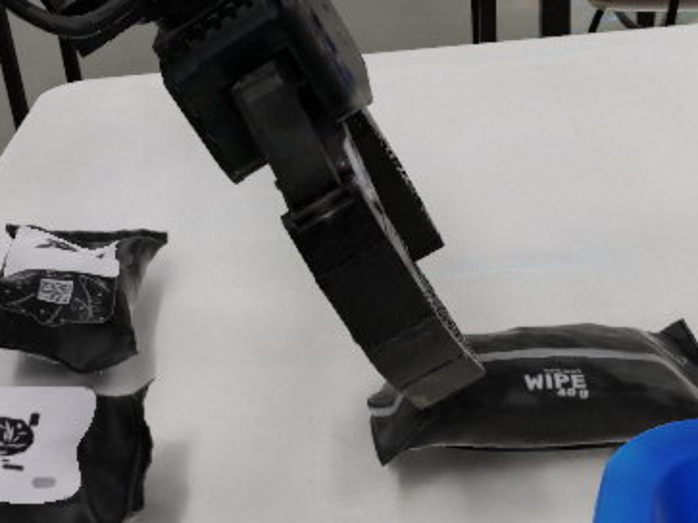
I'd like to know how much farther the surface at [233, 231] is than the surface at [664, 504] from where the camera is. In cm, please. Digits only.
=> 43.7
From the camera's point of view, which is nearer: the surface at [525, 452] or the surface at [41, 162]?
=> surface at [525, 452]
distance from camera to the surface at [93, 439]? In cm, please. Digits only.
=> 43.6
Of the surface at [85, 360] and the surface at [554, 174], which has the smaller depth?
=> surface at [85, 360]
